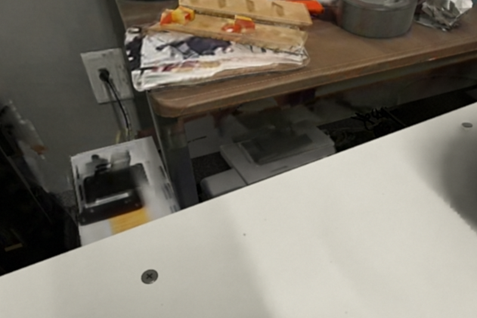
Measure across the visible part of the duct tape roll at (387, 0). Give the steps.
Physical span ≈ 11.3 cm
Edges: (338, 4), (413, 15)
Span in pixels = √((413 − 338)² + (15 − 4)²) = 76 px
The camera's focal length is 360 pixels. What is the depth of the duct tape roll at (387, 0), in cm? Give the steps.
Depth = focal length × physical span ÷ span in pixels = 360 × 11.3 ÷ 76 = 53.5 cm
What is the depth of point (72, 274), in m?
0.194
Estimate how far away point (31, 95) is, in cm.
97.6
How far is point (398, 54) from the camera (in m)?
0.525
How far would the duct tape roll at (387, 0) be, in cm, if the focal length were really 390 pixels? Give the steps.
Depth = focal length × physical span ÷ span in pixels = 390 × 11.3 ÷ 76 = 58.0 cm
